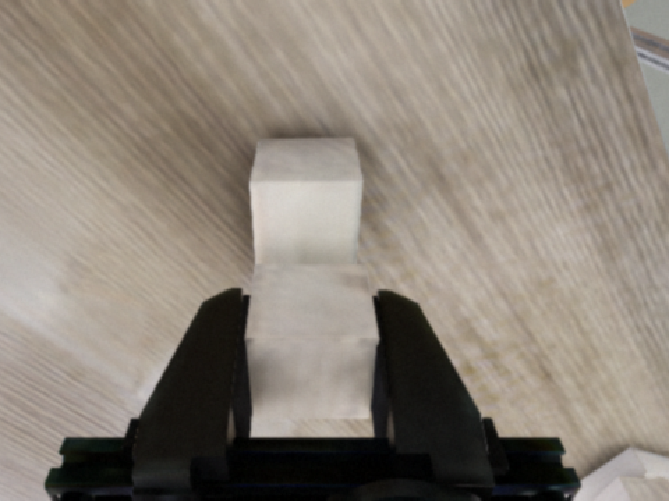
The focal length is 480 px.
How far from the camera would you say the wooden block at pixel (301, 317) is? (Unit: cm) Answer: Approximately 11.2 cm.
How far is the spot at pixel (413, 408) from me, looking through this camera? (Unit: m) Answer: Approximately 0.094 m.
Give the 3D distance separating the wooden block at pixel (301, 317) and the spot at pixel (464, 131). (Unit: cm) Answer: Approximately 8.2 cm.
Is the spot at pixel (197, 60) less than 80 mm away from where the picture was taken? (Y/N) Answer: N.
